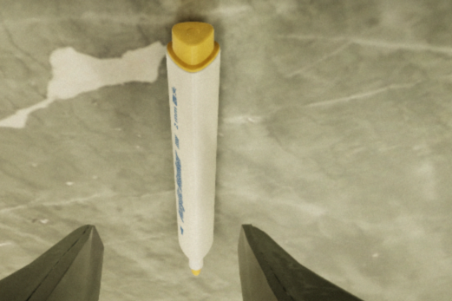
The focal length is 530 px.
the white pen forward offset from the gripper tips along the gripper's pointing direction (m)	0.02
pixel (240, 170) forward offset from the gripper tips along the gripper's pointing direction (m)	0.03
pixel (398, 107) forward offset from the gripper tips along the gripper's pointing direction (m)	0.03
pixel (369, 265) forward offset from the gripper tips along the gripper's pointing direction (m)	0.03
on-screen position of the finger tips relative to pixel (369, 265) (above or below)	above
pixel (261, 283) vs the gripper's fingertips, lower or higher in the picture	lower
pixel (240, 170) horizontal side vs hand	right
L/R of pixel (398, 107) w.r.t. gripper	right
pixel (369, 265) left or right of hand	right
